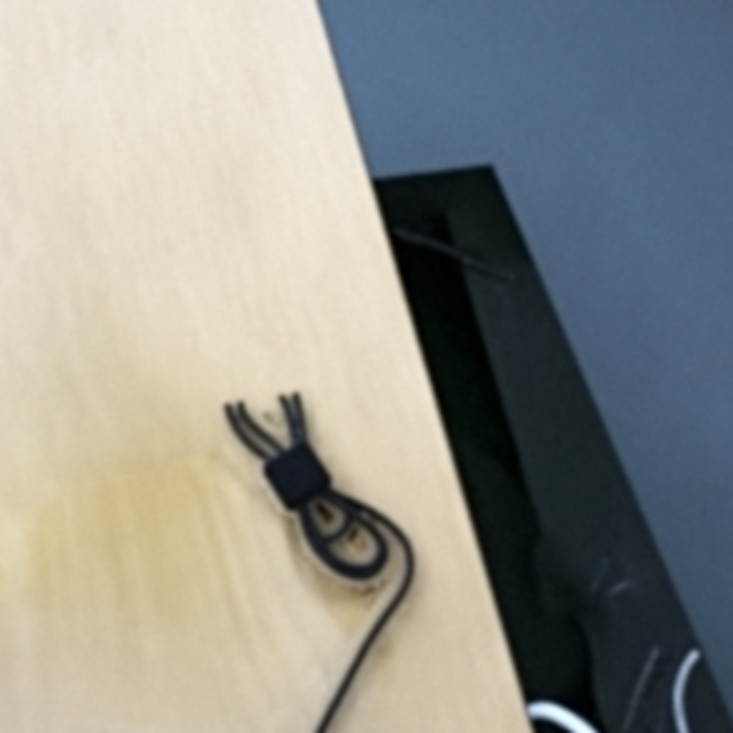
Is the spot at column 636, row 323 or the spot at column 471, row 601 the nearer one?
The closer one is the spot at column 471, row 601.
Is the spot at column 76, row 474 or the spot at column 323, row 116 the nearer one?
The closer one is the spot at column 76, row 474.
Is the spot at column 196, row 569 or the spot at column 261, row 243 the nearer one?
The closer one is the spot at column 196, row 569.
please estimate depth for the spot at column 253, row 313
It's 50 cm away.
Any idea how far the spot at column 261, row 243 is from the spot at column 323, row 116?
It's about 9 cm.
Can you estimate how far the spot at column 471, row 601 is from the spot at column 76, row 474?
Just about 19 cm.
For the log: distance between the spot at column 636, row 323 and the spot at column 253, row 313?
97 cm or so.
